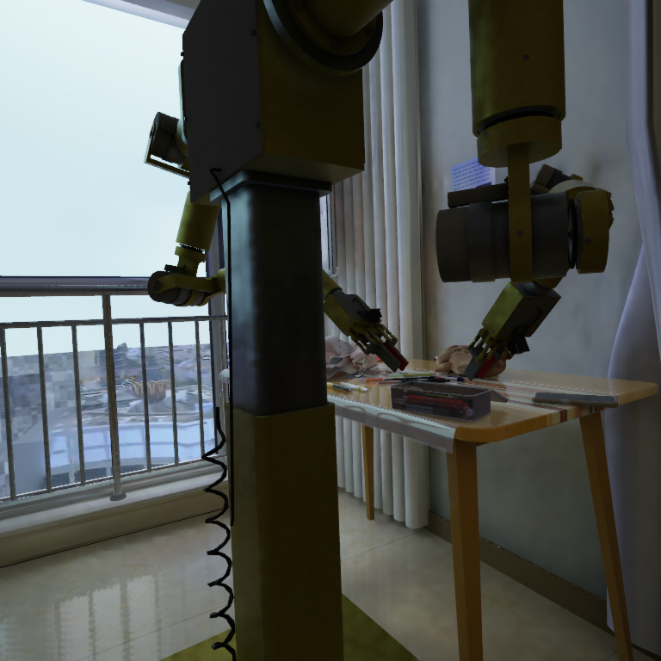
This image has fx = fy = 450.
dist the black phone at x=549, y=396 to the point at x=161, y=635? (Unit: millimetres) Number only.
=> 1310
Estimate the distance from the camera to the translucent pencil box at x=441, y=401. (Unit: millimetres) Number only.
=> 845
What's the depth of the black phone at x=549, y=396 in this frame? (Unit: millimetres) Number only.
=> 954
Check: the point at x=153, y=589 nearer than 700 millimeters to camera? Write 1 for yes and 0 for no.
=> 0
Which of these two is further from the camera: the point at x=660, y=7, the point at x=542, y=263?
=> point at x=660, y=7
Range to the point at x=201, y=287? (Unit: millimetres) Number only.
=> 1106
How far is the point at x=161, y=635 from where the picture was taken? (Unit: millimetres) Number only.
=> 1360
